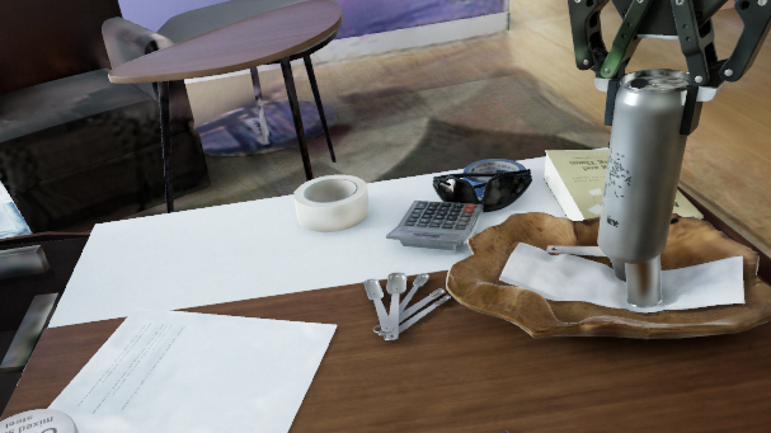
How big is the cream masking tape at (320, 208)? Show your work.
Physical size ≈ 10.8 cm
Opposite edges: (296, 209), (368, 197)
Size in the image = √((368 − 296)² + (209 − 197)²) = 73 px
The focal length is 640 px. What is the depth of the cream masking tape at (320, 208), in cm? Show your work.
Distance from the camera = focal length × physical size / size in the image = 640 × 10.8 / 73 = 94.7 cm
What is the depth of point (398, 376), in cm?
66.8
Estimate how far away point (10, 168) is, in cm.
179.0
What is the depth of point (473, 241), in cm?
76.5
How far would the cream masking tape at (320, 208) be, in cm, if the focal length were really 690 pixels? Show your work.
Distance from the camera = focal length × physical size / size in the image = 690 × 10.8 / 73 = 102.1 cm
